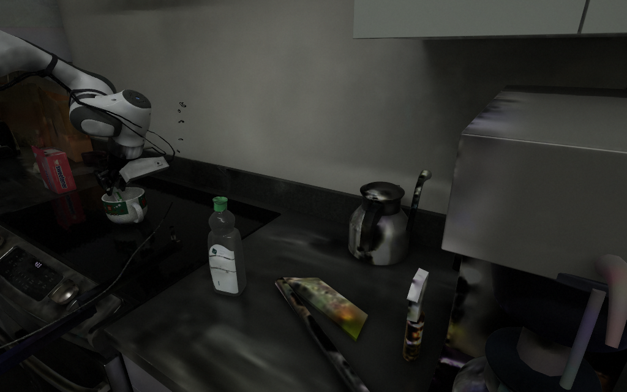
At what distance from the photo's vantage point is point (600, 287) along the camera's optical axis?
9.59 inches

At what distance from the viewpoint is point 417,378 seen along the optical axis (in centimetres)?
57.9

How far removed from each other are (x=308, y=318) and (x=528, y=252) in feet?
1.61

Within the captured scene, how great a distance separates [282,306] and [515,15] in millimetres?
644

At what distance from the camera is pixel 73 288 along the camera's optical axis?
31.13 inches

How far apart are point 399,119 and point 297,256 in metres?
0.45

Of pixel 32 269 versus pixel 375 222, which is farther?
pixel 32 269

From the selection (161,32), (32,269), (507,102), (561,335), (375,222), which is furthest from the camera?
(161,32)

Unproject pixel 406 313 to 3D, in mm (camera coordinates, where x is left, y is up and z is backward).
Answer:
(-195, -248, -720)

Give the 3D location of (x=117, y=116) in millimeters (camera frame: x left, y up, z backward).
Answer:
(489, 199, -851)

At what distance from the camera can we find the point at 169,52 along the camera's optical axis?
1.26m

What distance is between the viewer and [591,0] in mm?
363

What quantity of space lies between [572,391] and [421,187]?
0.50 meters

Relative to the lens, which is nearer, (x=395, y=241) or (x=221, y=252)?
(x=221, y=252)

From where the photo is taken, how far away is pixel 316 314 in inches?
28.35

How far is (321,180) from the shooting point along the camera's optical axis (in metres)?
1.10

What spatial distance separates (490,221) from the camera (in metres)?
0.27
